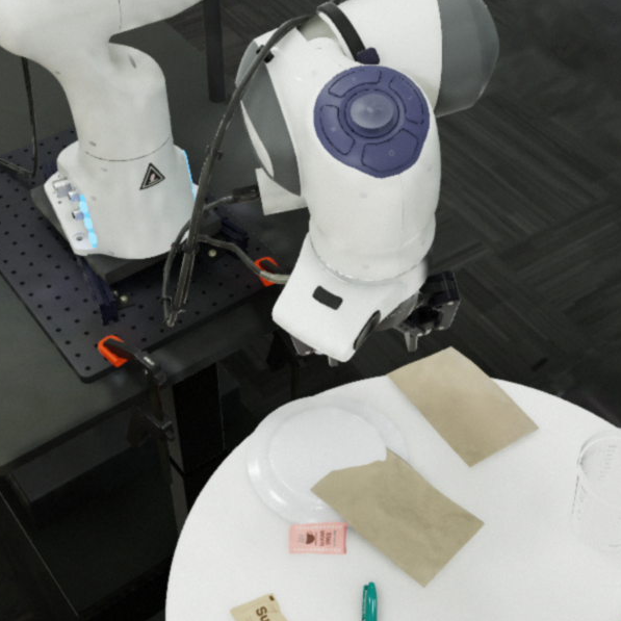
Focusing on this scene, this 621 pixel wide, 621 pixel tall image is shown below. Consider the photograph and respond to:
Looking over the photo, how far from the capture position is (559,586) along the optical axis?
106.2 cm

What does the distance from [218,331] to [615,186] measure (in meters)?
1.678

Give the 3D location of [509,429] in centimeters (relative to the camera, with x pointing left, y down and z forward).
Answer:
(-23.3, 13.9, 119.8)

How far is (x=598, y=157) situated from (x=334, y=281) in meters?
2.161

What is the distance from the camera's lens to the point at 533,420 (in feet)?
3.976

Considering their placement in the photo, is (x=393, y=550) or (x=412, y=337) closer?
(x=412, y=337)

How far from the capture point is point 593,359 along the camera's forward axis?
2216 mm

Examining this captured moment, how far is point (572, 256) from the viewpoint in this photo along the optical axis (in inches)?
95.92

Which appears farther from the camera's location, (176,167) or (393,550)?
(176,167)

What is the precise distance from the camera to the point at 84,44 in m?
1.016

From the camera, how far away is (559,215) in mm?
2536

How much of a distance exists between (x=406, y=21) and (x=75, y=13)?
45.4 cm

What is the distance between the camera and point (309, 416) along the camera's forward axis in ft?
3.925

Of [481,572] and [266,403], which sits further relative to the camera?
[266,403]

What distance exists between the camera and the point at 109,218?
1.199 metres

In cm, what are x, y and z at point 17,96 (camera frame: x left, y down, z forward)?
(46.9, -34.3, 158.7)

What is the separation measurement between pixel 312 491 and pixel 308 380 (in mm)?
1048
